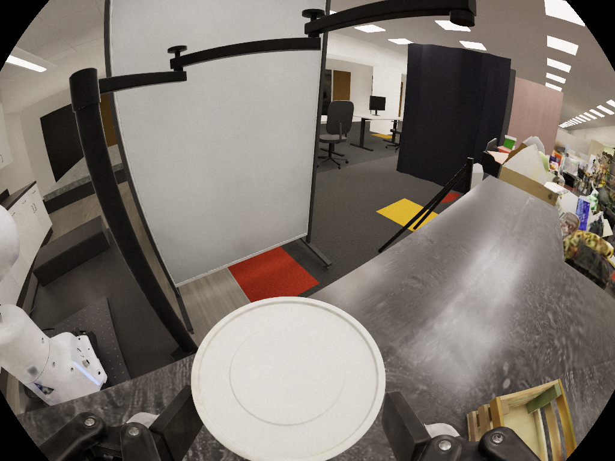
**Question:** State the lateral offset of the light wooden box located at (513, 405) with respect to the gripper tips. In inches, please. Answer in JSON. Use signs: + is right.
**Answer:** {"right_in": 10}

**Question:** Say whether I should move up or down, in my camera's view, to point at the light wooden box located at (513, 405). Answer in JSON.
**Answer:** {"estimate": "down"}

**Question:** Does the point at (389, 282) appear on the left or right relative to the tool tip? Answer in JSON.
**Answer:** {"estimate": "right"}

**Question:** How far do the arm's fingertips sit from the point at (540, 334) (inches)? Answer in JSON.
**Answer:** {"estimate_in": 16}

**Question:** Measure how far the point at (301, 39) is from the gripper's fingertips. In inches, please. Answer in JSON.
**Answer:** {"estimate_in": 16}

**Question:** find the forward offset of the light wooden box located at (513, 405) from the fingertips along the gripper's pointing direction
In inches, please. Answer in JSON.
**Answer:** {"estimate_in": 2}

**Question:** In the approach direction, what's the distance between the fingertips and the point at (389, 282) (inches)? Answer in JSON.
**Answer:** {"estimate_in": 10}

